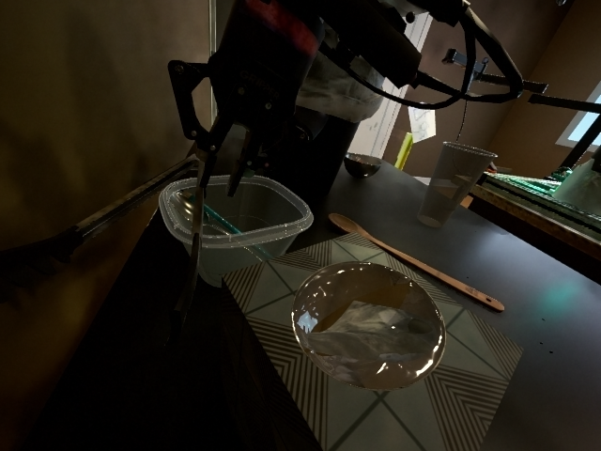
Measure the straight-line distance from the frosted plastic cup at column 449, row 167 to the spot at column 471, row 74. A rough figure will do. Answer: Around 15 in.
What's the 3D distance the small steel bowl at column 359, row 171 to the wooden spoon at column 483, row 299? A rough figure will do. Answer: Around 18 in.
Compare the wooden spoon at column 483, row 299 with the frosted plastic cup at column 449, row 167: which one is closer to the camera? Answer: The wooden spoon.
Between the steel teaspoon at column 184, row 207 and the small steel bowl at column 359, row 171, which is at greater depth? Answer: The small steel bowl.
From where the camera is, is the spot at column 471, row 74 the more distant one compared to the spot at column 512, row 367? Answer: Yes.
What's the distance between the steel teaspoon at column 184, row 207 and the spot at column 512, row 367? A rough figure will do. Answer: Around 12 in.
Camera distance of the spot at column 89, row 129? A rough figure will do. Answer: Around 9 in.
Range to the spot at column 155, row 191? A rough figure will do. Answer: Around 10 in.
